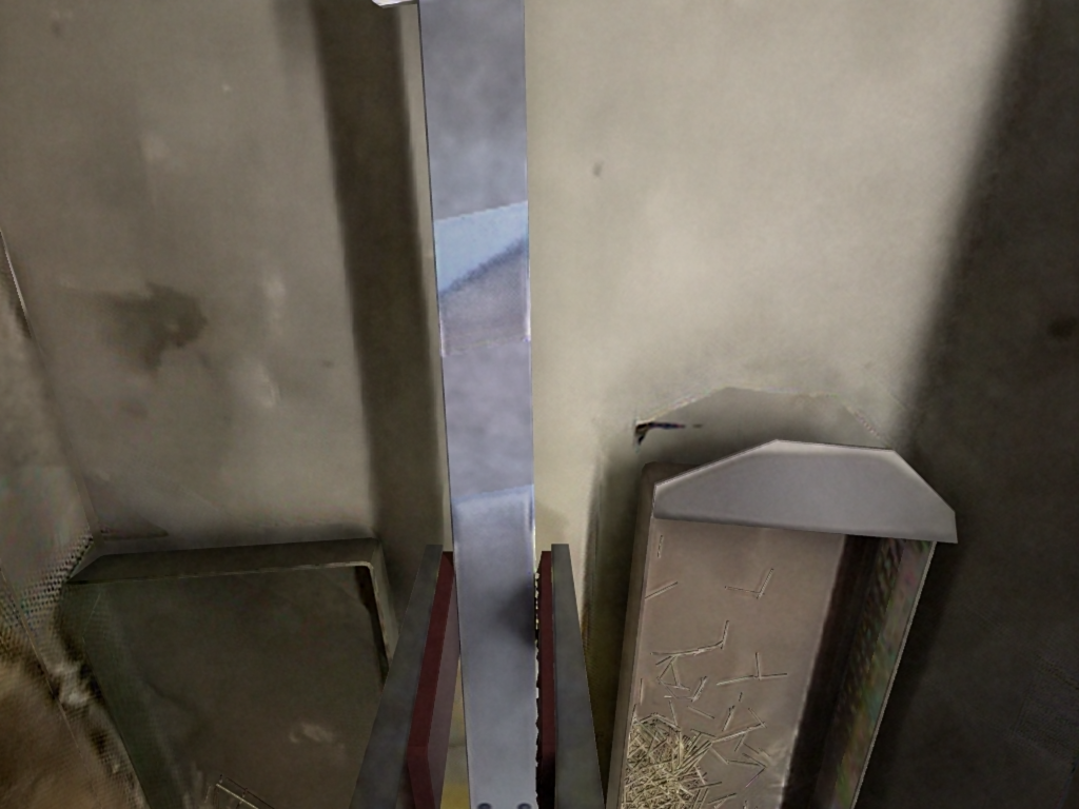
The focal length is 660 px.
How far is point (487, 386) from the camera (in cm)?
11.1
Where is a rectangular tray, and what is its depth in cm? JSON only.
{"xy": [793, 634], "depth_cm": 18.5}
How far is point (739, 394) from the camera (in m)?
0.160
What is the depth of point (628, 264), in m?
0.147
